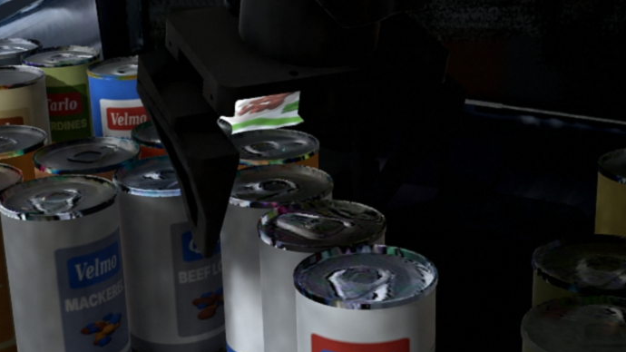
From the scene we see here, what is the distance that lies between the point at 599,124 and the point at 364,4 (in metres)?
0.260

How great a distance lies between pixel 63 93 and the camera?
760 millimetres

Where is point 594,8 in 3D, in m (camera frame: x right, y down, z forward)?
(0.154, -0.092, 0.627)

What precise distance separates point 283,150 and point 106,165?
8.7 cm

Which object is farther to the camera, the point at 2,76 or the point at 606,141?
the point at 2,76

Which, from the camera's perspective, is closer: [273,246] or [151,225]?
[273,246]

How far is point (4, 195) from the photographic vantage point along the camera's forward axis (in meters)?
0.514

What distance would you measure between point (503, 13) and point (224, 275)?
24.0cm

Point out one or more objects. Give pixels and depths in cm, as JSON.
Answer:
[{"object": "grey can", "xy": [57, 280], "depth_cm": 49.6}]

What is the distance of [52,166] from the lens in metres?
0.556

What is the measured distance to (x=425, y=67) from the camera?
0.461 m

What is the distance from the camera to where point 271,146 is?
578 millimetres

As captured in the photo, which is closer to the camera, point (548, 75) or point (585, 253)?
point (585, 253)

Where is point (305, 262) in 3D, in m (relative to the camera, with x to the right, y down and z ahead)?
(-0.003, 0.033, 0.433)

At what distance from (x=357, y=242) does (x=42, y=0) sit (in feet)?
1.962

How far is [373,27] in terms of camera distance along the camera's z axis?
449mm

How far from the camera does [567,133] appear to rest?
2.136 feet

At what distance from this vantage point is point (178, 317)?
1.745 feet
